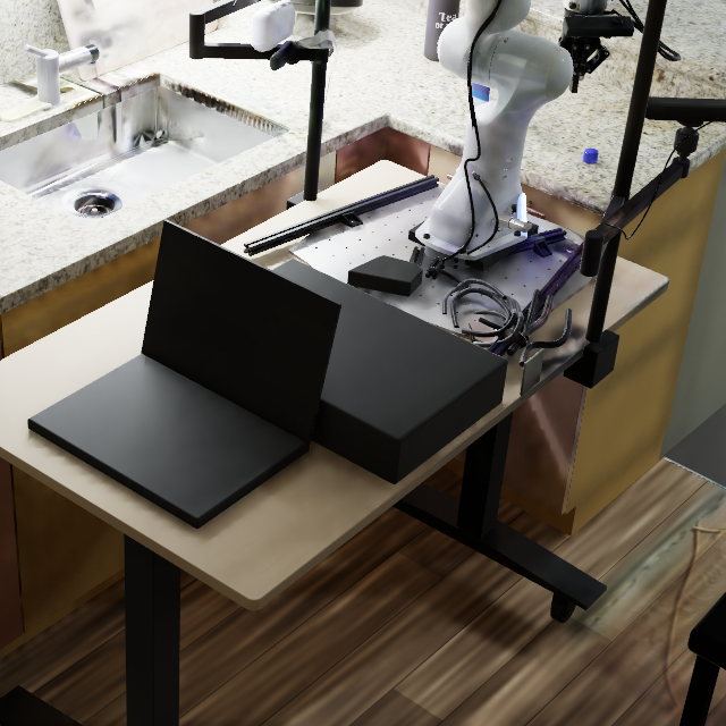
Operator: Which sits in front relative to the camera, point (135, 126) or the laptop at pixel (269, 338)?
Robot: laptop at pixel (269, 338)
Operator: Compute the norm of the vector from the laptop at pixel (269, 338) to point (601, 642). Measure in metres. Just the number.
Robot: 1.32
Operator: Let me know the depth of point (314, 545). Measure in metres. Just the number.
Robot: 2.37
Operator: distance camera point (601, 642)
Measure in metres. Just the number.
Robot: 3.49
Operator: How far off is point (470, 131) from whoever took this picture? Measure in metres. Just the number.
Robot: 2.99
Operator: Looking at this photo, what's the depth of point (157, 672)? Measure in metres. Just the number.
Robot: 2.66
Operator: Find the depth of point (717, 11). Measure in metres. Just the number.
Robot: 3.73
